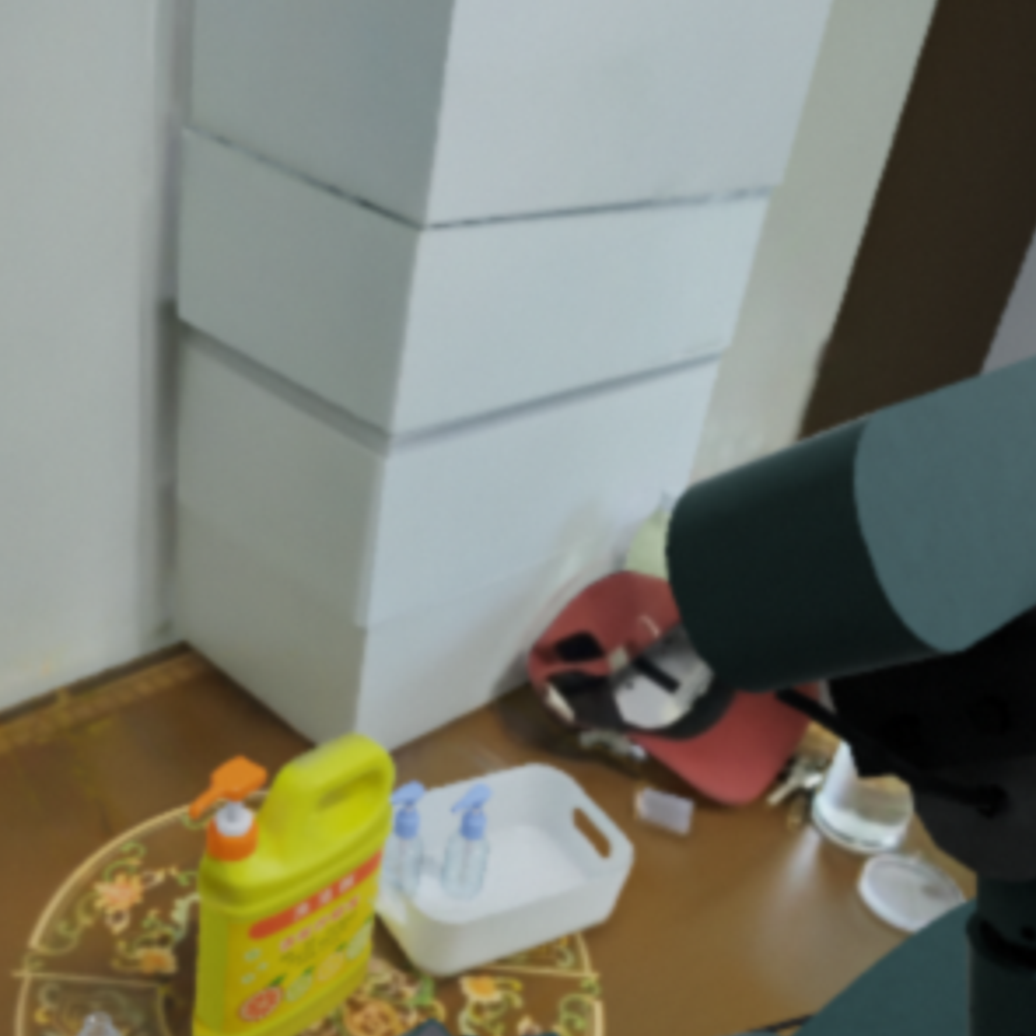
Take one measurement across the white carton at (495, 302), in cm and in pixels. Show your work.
Physical span ≈ 54.9 cm
Edges: (178, 269), (734, 327)
Span in pixels = √((734 − 178)² + (327 − 269)²) = 559 px
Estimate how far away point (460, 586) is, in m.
1.18
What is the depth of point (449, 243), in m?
0.95
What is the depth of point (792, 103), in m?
1.20
